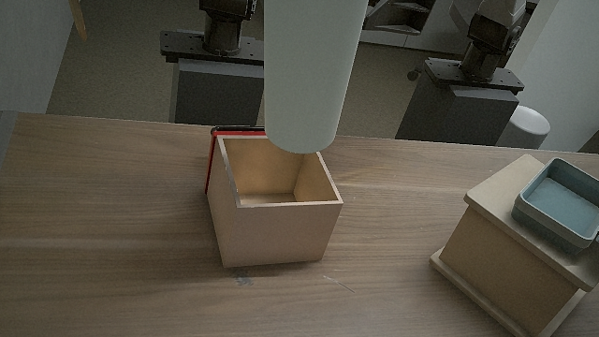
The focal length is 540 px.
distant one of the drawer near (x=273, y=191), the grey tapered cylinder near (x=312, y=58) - The drawer
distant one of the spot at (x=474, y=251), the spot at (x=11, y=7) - The spot at (x=11, y=7)
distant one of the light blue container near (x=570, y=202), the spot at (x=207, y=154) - The spot at (x=207, y=154)
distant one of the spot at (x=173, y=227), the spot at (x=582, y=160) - The spot at (x=582, y=160)
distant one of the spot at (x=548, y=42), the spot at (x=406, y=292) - The spot at (x=548, y=42)
